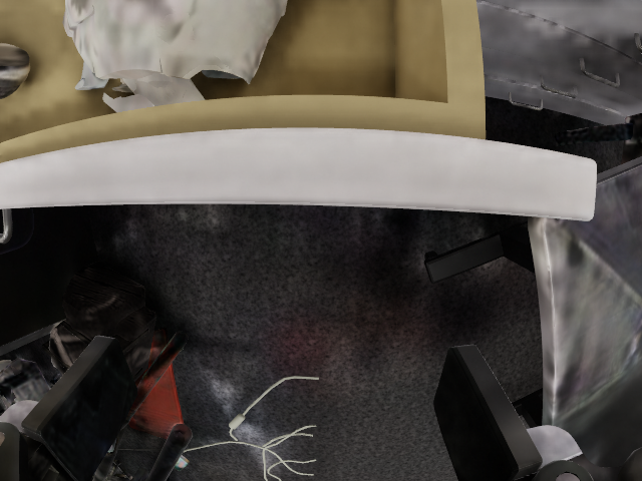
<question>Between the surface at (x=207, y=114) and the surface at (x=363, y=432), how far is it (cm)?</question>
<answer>Approximately 123.2 centimetres</answer>
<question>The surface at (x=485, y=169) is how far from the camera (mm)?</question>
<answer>Approximately 72 millimetres</answer>
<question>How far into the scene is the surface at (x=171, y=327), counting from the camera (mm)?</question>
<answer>Approximately 1016 millimetres</answer>
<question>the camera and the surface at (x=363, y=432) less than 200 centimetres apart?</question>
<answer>Yes</answer>
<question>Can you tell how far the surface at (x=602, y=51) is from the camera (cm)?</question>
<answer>Approximately 30.6 centimetres</answer>
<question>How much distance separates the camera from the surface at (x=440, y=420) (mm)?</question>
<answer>Approximately 70 millimetres</answer>
